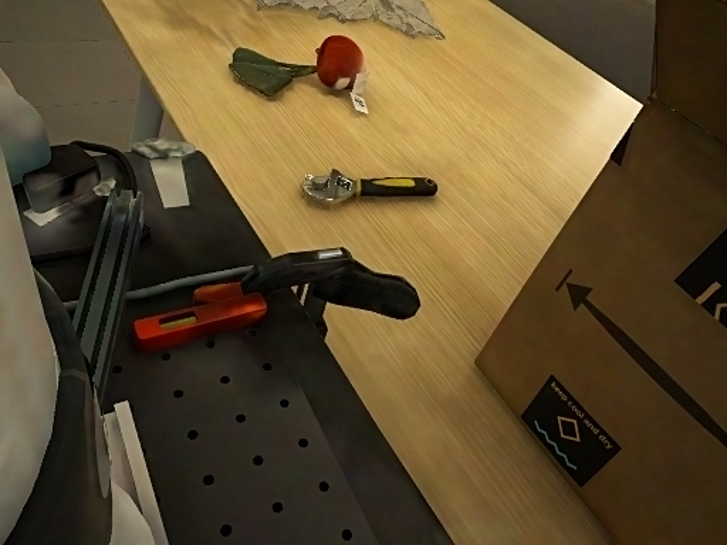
What's the length of the vector from the adjustable wrench near (419, 186) to the plush radish near (332, 56)?
A. 37.2 centimeters
B. 16.6 centimeters
C. 11.1 centimeters
D. 24.8 centimeters
D.
Which would the camera see as farther away: the adjustable wrench near (419, 186) or the plush radish near (332, 56)?
A. the plush radish
B. the adjustable wrench
A.
Calculate the distance from point (29, 115) to point (132, 19).
A. 53.8 centimeters
B. 89.0 centimeters
C. 32.5 centimeters
D. 147.2 centimeters
A.
is point (105, 398) further away than 10 centimeters from cam
A. No
B. Yes
B.
